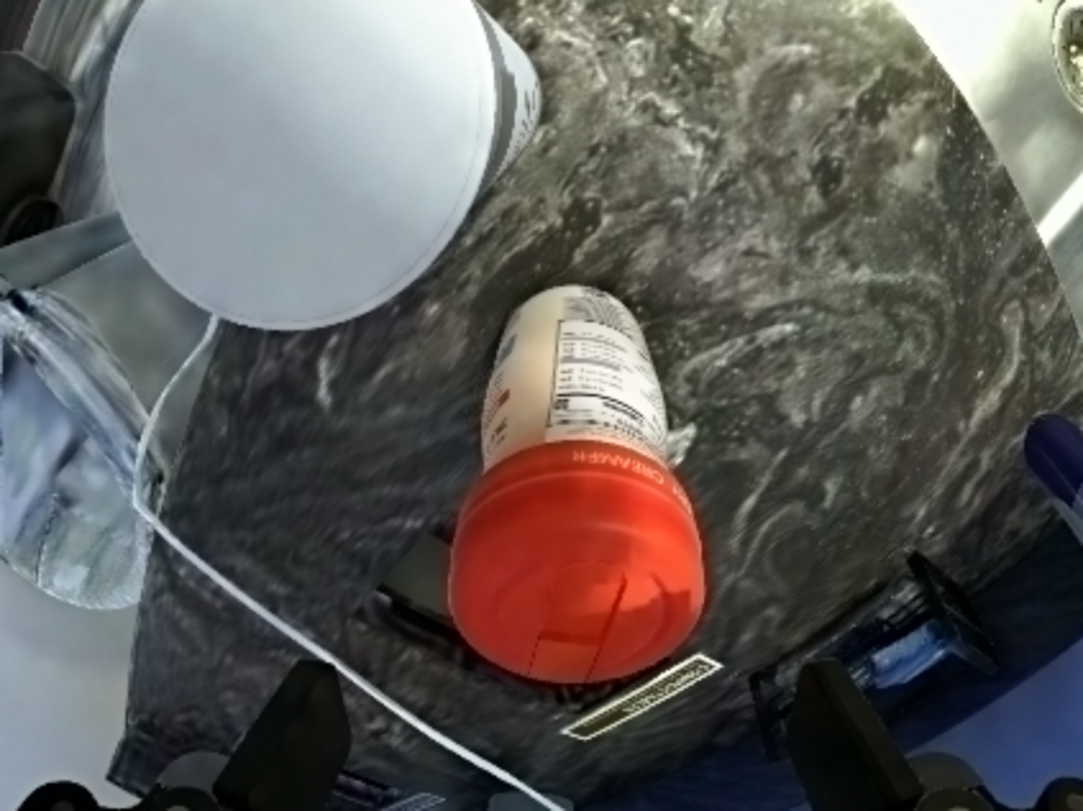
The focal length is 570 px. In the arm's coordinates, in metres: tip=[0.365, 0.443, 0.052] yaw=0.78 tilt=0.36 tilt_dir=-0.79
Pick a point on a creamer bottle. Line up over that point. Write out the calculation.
Creamer bottle: pixel (585, 333)
Spot straight below the gripper: (570, 557)
Gap right in the image ≈ 0.006 m
Gap up in the image ≈ 0.013 m
Image right, in the arm's axes = (cos(yaw), sin(yaw)) = (cos(0.78), sin(0.78)) = (0.711, 0.703)
Image up, in the arm's axes = (-sin(yaw), cos(yaw)) = (-0.703, 0.711)
Move = gap right * image right + gap up * image up = 0.006 * (0.711, 0.703) + 0.013 * (-0.703, 0.711) = (-0.005, 0.013) m
Goal = tip + move = (0.365, 0.443) + (-0.005, 0.013) = (0.360, 0.456) m
Distance to move = sqrt((-0.005)^2 + 0.013^2) = 0.014 m
Lined up to begin with (within 0.02 m)? 0.014 < 0.02, so yes
